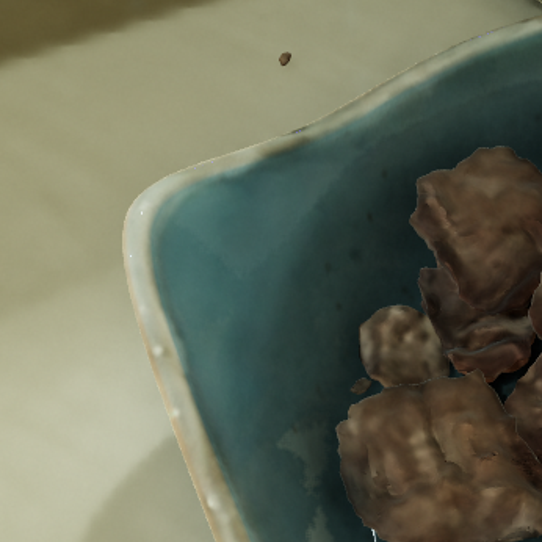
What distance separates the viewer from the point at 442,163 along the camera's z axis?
0.271 meters

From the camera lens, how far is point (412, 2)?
1.078ft

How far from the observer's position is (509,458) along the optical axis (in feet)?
0.758

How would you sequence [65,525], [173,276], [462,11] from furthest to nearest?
[462,11] > [65,525] > [173,276]

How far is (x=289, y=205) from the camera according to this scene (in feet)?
0.809

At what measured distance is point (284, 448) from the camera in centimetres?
23.2

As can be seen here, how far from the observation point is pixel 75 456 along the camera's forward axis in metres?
0.256

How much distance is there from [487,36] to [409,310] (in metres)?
0.055

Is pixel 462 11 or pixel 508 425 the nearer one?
pixel 508 425

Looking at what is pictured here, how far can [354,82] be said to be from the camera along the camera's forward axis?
313 mm

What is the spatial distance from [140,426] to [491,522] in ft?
0.213

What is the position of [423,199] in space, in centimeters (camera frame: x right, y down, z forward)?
(2.6, -1.2, 25.4)

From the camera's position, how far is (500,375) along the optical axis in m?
0.257

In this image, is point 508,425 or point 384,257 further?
point 384,257

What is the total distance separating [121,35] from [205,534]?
0.401 feet

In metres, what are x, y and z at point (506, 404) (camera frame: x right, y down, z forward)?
(0.038, 0.022, 0.242)

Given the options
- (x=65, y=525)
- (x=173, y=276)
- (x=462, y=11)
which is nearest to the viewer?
(x=173, y=276)

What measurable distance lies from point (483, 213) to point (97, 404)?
0.245 ft

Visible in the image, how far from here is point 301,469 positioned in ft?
0.768

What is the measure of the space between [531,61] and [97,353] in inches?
3.75

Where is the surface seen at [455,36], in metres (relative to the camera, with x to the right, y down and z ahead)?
(0.040, -0.050, 0.322)

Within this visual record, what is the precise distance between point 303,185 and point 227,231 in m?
0.019
